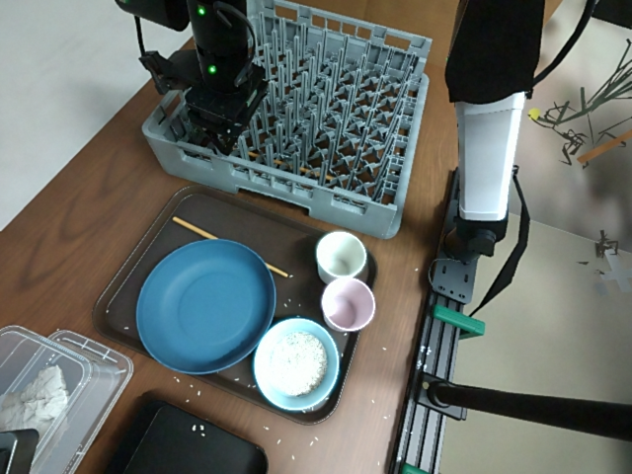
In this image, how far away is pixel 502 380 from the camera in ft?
3.900

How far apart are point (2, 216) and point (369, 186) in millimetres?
667

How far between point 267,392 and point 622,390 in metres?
1.615

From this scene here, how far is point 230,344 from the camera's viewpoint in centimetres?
45.9

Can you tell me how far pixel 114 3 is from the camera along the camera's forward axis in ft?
1.834

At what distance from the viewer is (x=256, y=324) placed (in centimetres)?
47.2

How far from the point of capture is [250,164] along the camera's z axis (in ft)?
1.618

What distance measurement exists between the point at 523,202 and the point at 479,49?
235mm

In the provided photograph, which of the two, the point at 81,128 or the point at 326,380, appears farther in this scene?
the point at 81,128

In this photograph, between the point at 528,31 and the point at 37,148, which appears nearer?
the point at 528,31

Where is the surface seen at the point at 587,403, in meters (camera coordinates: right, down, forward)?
(0.199, 0.122, 0.215)

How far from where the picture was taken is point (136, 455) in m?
0.395

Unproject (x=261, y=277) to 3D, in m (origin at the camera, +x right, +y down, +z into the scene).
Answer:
(-0.093, 0.069, 0.496)

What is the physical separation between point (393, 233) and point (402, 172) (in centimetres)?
14.9

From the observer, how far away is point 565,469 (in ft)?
3.529

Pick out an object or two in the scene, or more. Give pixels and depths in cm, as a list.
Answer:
- clear lid [127, 364]: 44.0 cm
- rice [276, 370]: 44.7 cm
- light blue bowl [332, 372]: 42.7 cm
- blue plate [229, 316]: 47.7 cm
- pink cup [352, 311]: 49.6 cm
- grey dishwasher rack [219, 175]: 54.1 cm

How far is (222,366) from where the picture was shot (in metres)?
0.407

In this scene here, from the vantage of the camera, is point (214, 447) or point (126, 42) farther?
point (126, 42)
